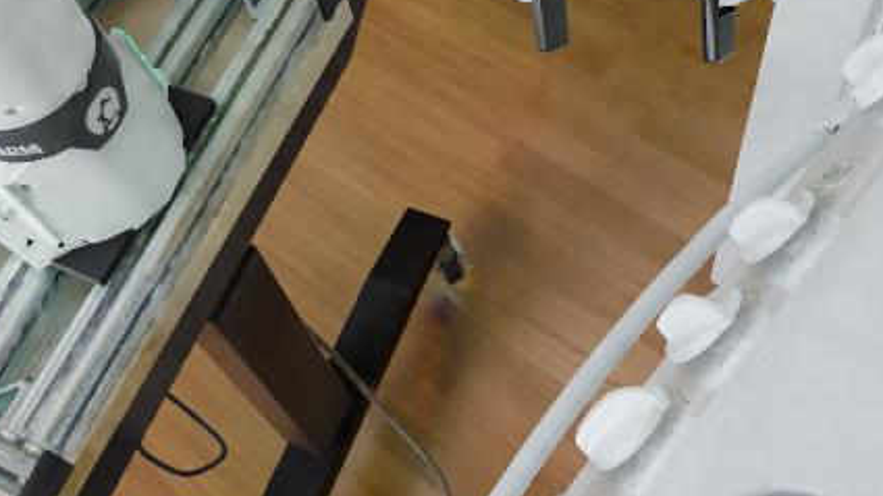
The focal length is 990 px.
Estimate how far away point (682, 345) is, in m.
0.515
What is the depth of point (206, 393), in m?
1.506
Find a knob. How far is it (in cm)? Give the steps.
Position in the image: (759, 227)
Endpoints: (737, 251), (797, 191)
Span in the image = √((797 - 737)² + (251 - 191)²) = 85 px
True span ≈ 4.6 cm
Distance from the camera = focal length · true span / span in the image = 990 · 4.6 / 85 = 53.6 cm
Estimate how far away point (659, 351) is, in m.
1.390
